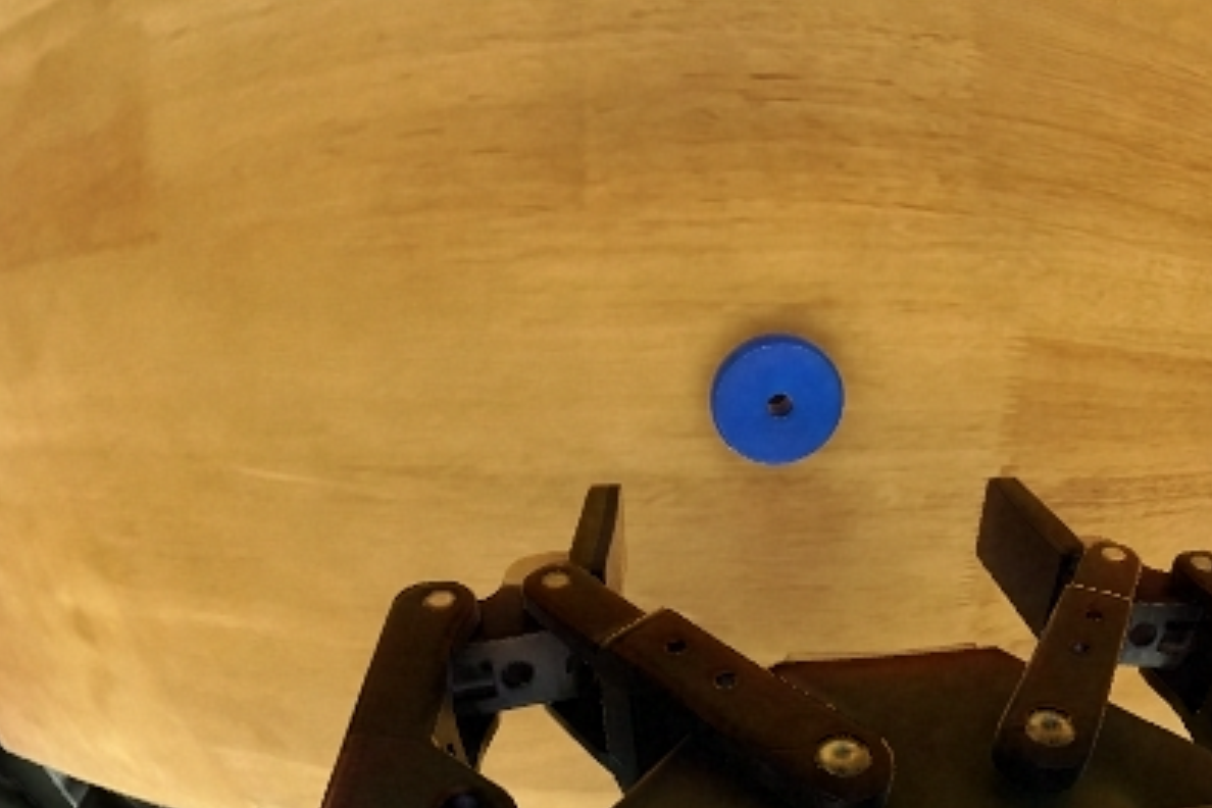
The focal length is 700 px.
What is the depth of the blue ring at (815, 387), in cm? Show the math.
Physical size ≈ 3.8 cm
Opposite edges: (710, 399), (843, 399)
Apparent size = 843 - 710 = 133 px
Distance = focal length × physical size / apparent size = 700 × 3.8 / 133 = 20.0 cm
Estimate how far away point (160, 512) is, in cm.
20.7
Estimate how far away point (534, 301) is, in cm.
19.0
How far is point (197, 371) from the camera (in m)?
0.189
